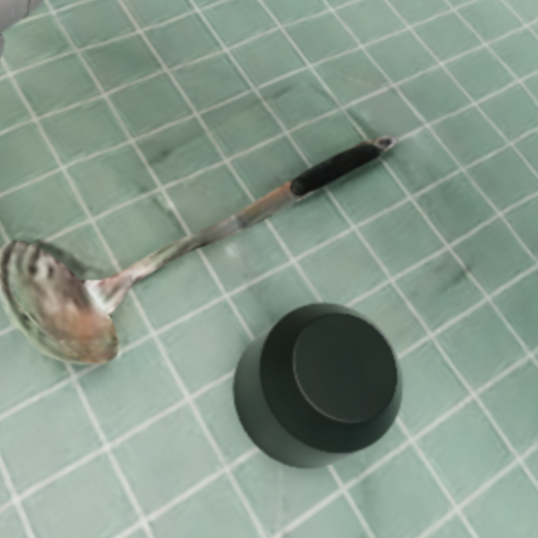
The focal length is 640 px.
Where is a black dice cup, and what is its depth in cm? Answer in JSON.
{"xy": [289, 377], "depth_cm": 28.3}
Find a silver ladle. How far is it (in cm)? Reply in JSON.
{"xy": [34, 311], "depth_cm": 32.9}
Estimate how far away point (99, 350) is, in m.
0.323
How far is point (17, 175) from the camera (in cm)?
37.8
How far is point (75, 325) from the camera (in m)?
0.338
